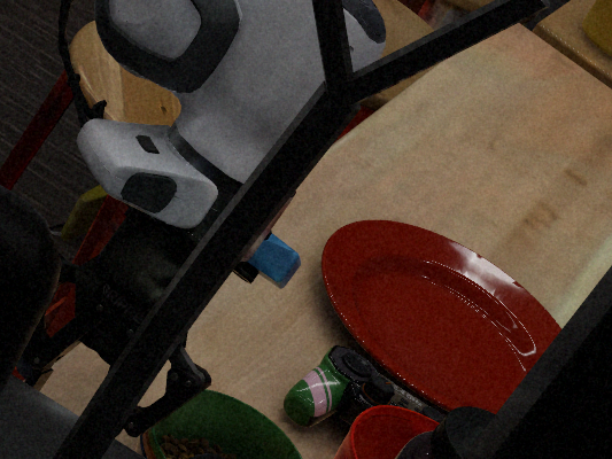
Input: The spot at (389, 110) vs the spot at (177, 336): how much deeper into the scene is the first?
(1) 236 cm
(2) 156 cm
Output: 2
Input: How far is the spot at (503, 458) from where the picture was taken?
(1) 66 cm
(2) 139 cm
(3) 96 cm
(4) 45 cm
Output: 4
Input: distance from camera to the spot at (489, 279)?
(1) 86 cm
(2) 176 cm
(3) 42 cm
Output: 2
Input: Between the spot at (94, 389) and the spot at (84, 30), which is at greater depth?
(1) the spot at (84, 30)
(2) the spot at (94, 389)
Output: 1
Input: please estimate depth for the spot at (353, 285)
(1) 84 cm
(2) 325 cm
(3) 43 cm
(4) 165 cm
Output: 4
